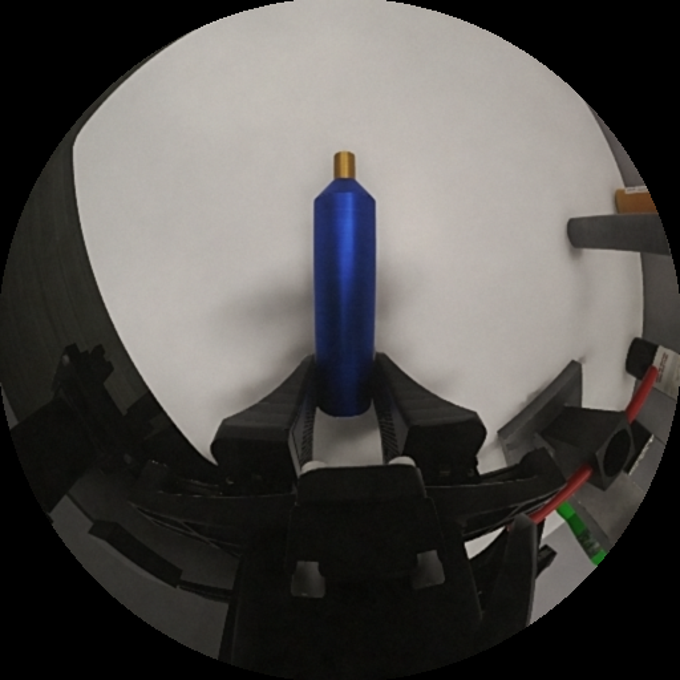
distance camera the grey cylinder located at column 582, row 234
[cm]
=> 10.2 centimetres
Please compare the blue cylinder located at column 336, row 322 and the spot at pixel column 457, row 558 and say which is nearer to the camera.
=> the spot at pixel column 457, row 558
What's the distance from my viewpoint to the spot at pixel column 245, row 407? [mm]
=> 150 millimetres
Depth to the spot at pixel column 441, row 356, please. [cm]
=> 14.4 centimetres
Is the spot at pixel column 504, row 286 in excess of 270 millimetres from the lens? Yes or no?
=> no
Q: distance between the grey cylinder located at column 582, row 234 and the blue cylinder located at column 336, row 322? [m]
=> 0.208 metres
